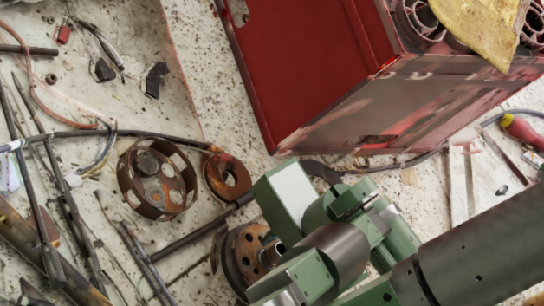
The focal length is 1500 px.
Question: If you stretched a string from the rusty holed disc at pixel column 152, row 212 straight to the yellow work glove at pixel column 498, row 10, how long would it be? A rough figure will do. Spell it out.
Answer: fifty centimetres

Question: Please tell me the depth of pixel column 222, row 128 as seen from the camera. A rough figure will do. Spell it out.
Answer: one hundred eighty-nine centimetres

Question: i need the depth for the yellow work glove at pixel column 498, row 10
A rough figure will do. Spell it out.
Answer: one hundred eighty-six centimetres

Question: Measure pixel column 210, row 68 to pixel column 262, row 231, straight line. A rough figure will do. Spell it out.
Answer: twenty-four centimetres

